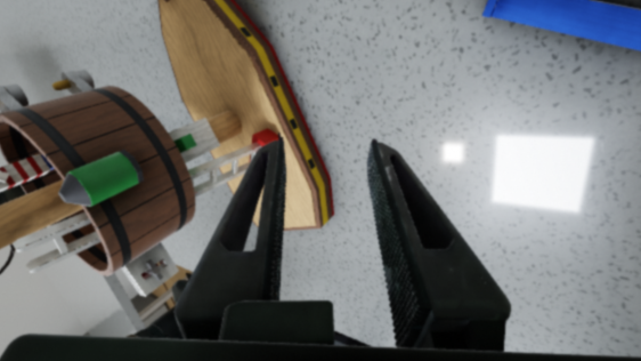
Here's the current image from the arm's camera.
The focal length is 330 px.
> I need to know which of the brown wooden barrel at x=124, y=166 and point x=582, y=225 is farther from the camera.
Point x=582, y=225.
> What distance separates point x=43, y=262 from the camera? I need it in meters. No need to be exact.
0.17 meters.
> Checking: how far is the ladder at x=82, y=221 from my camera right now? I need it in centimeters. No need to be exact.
17 centimeters.
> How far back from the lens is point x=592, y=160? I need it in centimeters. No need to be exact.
18 centimeters.
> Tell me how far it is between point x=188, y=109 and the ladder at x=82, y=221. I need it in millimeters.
167 millimeters.
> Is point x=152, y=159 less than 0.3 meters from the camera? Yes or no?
Yes.
